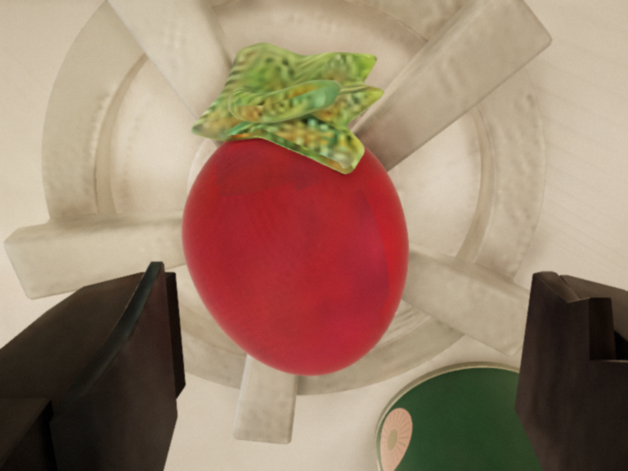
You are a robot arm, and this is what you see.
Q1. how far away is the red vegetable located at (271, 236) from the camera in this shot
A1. The camera is 4.1 inches from the red vegetable located at (271, 236).

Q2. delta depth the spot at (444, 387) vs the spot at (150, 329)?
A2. 4.3 inches farther.

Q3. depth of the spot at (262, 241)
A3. 4.2 inches from the camera.

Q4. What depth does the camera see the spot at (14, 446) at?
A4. Somewhere near 1.9 inches.

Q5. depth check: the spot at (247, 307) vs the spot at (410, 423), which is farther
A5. The spot at (410, 423) is further away.

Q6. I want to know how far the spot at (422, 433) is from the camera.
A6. Depth: 6.9 inches.

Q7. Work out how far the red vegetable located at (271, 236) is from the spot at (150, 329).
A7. 1.4 inches or so.

